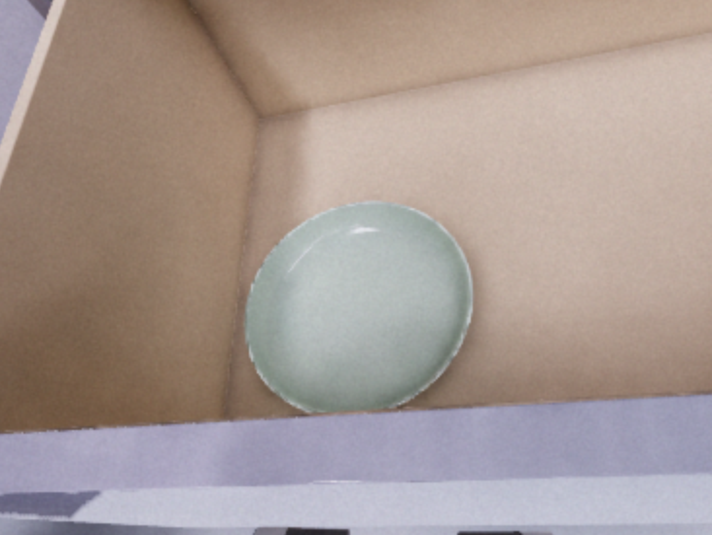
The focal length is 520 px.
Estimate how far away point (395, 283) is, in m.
0.457
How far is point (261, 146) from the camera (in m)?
0.565
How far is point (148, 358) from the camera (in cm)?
36.3
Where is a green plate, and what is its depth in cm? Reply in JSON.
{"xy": [349, 288], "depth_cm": 46.6}
